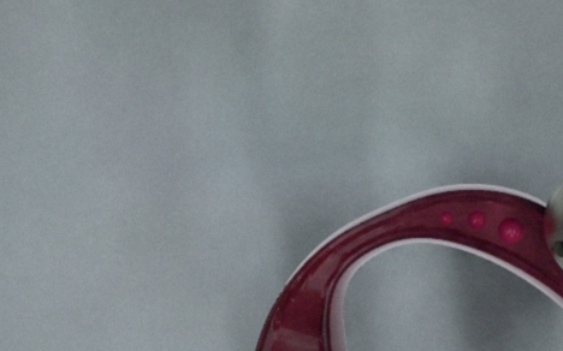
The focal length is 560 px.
What's the distance from my viewpoint to the surface at (377, 174)? Roughly is fine. Say it as you would aloud. -> fifteen centimetres
Please verify whether the lens is less than 9.9 centimetres from the surface at (25, 7). True or false? -> false
Estimate how far from the lens the surface at (277, 281) is. Roughly is fine. Say it as you would aloud. -> fifteen centimetres
Which of the surface at (288, 309) and the surface at (262, 53) is the camera farther from? -> the surface at (262, 53)
does the surface at (485, 304) exceed 7.5 centimetres in distance from the camera
True or false? -> true
Can you tell how far the surface at (239, 79) is from the camera? Roughly is fine. Say it as you would aloud. -> fifteen centimetres
